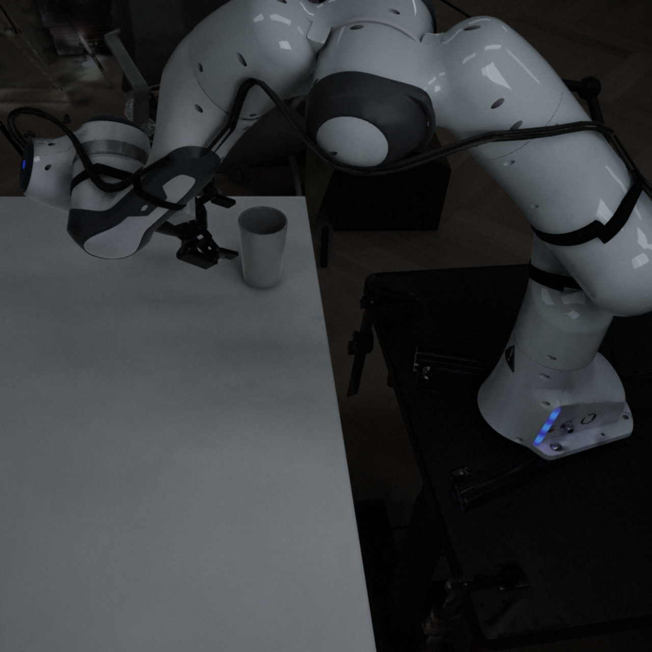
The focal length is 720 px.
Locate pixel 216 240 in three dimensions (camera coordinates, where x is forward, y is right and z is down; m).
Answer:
(1.403, -0.213, -0.165)

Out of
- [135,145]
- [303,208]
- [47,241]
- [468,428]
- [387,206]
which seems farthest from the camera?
[387,206]

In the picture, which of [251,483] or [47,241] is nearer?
[251,483]

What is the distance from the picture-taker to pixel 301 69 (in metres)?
0.692

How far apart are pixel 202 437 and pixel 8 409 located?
0.293m

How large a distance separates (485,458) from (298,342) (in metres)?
0.370

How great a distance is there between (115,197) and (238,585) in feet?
1.632

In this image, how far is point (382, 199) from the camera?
257.0 cm

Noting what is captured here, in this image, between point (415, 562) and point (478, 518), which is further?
point (415, 562)

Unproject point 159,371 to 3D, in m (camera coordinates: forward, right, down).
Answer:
(1.153, -0.265, 0.072)

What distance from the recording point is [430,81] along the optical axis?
2.165 feet

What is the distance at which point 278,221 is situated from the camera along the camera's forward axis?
128.0cm

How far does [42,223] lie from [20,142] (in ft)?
1.281

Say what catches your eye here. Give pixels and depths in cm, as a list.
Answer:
- white cup (257,248): 123.7 cm

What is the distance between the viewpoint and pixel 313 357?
1198 millimetres

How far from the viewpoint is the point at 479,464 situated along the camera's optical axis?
102.4cm

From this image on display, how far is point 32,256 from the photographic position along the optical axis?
1329 mm

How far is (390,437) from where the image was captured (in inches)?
78.98
